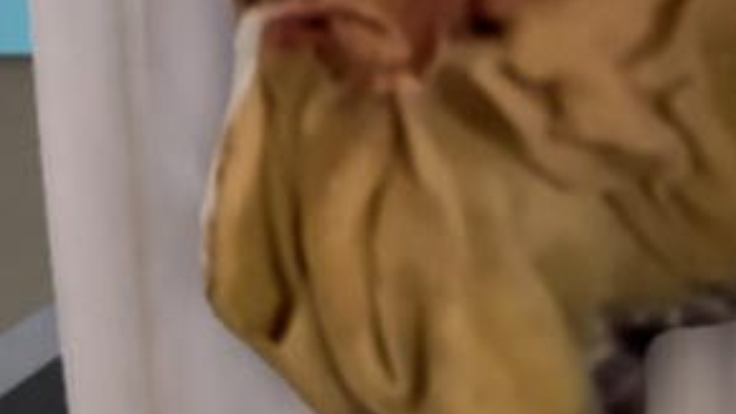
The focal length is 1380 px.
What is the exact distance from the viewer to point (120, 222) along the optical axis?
27.3 centimetres

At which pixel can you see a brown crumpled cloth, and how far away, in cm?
(648, 95), 24.1 cm

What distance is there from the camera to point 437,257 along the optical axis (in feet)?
0.811

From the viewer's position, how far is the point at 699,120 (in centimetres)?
24.2

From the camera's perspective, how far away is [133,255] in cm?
27.6

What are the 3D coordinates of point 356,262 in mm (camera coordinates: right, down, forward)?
(-2, 10, 254)

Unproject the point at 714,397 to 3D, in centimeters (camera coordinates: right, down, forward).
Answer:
(7.1, 3.9, 28.7)

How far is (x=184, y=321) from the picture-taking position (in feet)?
0.919

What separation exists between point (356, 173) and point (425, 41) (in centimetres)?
2.7

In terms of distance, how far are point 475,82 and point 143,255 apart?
0.080 m

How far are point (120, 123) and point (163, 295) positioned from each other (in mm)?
37

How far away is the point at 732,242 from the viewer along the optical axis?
243mm

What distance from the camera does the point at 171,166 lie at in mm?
271

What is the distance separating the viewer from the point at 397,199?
0.811 ft
